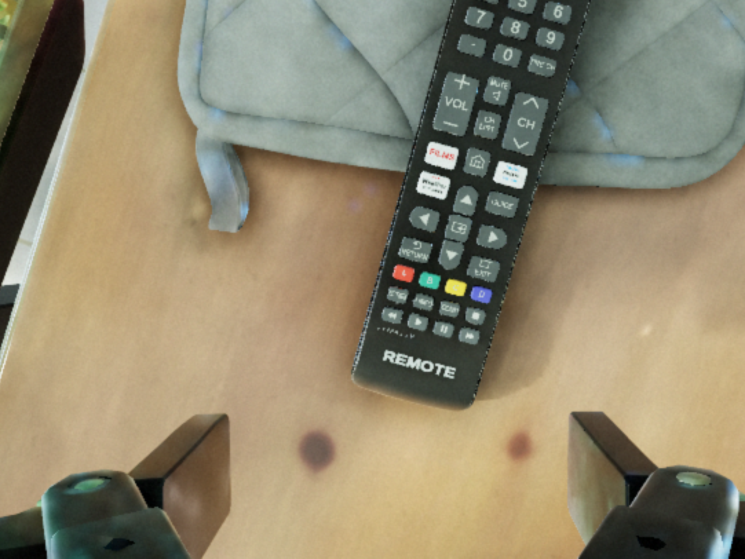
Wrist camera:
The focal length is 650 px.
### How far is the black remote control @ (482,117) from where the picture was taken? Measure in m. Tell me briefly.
Close to 0.213 meters.

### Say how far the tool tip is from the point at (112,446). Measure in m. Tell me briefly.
0.155 meters from the fingertips.

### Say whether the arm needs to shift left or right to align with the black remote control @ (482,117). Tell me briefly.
Pretty sure it's right.

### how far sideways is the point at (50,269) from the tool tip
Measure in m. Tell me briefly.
Maybe 0.134 meters to the left.

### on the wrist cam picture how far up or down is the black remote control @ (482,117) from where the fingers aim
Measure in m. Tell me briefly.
Offset is 0.086 meters up.

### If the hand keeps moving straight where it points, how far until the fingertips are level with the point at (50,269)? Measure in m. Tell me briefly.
The point at (50,269): 0.102 meters.

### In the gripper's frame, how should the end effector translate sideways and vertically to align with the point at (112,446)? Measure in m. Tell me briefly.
You'd move 0.112 meters to the left and 0.033 meters down.

